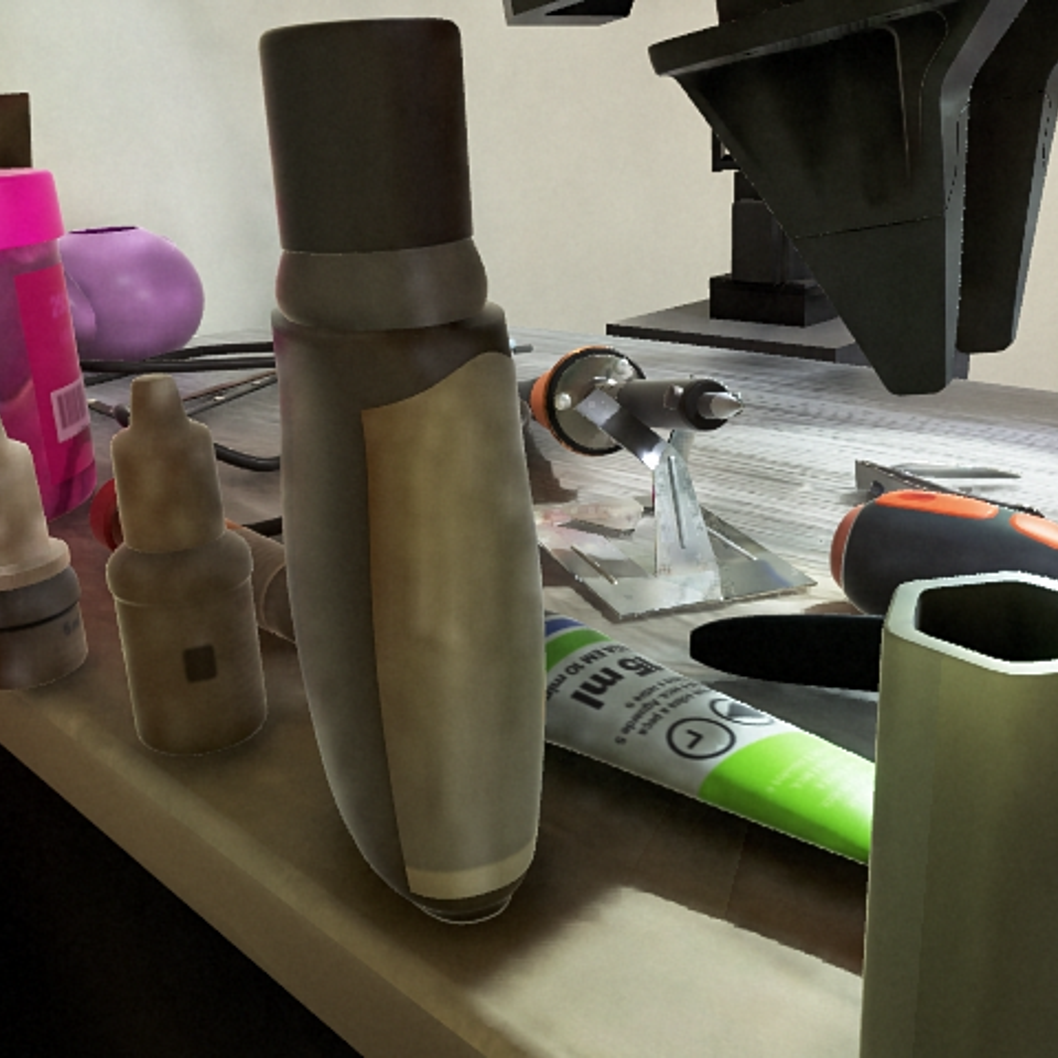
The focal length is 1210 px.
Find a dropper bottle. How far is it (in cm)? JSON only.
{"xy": [20, 631], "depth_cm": 25.7}
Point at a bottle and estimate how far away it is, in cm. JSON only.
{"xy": [433, 774], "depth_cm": 16.6}
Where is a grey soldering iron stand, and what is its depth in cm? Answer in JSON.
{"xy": [713, 549], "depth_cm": 31.4}
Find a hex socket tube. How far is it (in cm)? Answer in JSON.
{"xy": [1015, 935], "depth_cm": 10.4}
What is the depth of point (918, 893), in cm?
10.9
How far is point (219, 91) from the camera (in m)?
0.679
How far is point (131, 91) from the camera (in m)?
0.644
